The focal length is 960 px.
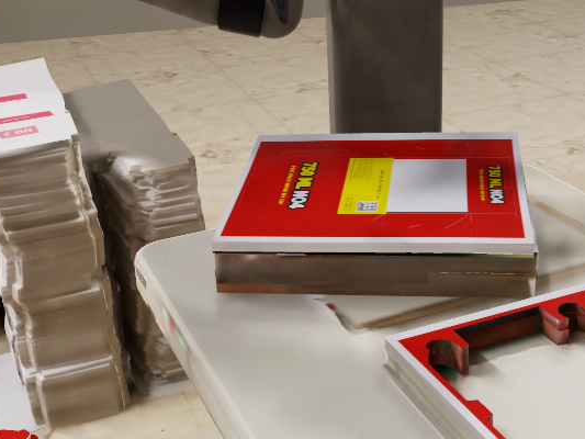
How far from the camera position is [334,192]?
1150 millimetres

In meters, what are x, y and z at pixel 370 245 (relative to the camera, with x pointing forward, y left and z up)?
(1.037, -0.084, -0.028)

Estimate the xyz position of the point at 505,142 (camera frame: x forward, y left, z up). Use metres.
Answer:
(1.242, -0.274, 0.100)

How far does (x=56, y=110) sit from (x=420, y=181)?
3.564ft

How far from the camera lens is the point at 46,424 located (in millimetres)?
2083

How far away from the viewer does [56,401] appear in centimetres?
205.4

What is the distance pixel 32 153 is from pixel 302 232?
923 mm

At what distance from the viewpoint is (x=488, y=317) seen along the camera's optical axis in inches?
37.47

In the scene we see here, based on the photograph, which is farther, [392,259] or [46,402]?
[46,402]

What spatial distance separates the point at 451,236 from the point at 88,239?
1.077 metres

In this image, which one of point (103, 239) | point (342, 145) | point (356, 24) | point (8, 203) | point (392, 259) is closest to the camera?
point (392, 259)

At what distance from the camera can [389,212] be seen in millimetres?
1095

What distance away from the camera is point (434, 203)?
1.106 meters

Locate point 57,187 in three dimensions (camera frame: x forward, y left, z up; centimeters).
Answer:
(187.1, 45.7, 6.3)

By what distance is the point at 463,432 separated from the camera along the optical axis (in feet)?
2.656

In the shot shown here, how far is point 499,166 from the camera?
3.872 feet

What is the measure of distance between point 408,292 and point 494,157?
0.817ft

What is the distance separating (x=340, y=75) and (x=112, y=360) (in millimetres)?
937

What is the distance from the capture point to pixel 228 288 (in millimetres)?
1089

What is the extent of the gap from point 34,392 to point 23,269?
30.2cm

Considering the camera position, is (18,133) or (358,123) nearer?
(358,123)

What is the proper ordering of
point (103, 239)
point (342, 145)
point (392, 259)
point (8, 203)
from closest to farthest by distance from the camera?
point (392, 259), point (342, 145), point (8, 203), point (103, 239)

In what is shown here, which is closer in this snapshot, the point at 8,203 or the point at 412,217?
the point at 412,217
